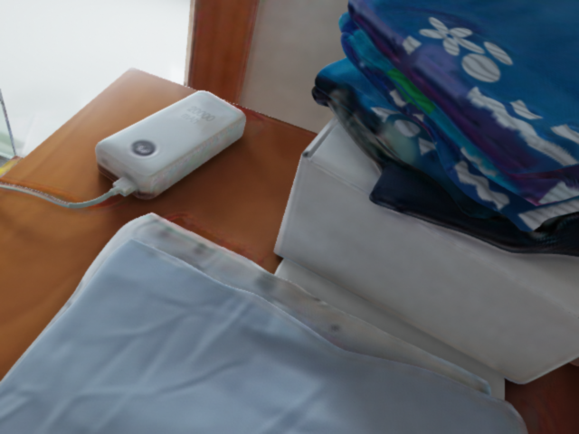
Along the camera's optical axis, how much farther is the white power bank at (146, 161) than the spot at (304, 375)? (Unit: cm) 9.9 cm
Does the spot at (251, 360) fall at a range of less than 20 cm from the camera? no
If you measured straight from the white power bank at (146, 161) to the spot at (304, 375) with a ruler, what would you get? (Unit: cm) 22.8 cm
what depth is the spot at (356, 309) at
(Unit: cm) 35.4 cm
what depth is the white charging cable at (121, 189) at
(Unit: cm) 36.5 cm
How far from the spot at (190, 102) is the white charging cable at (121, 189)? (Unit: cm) 14.0 cm
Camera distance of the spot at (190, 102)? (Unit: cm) 45.6 cm
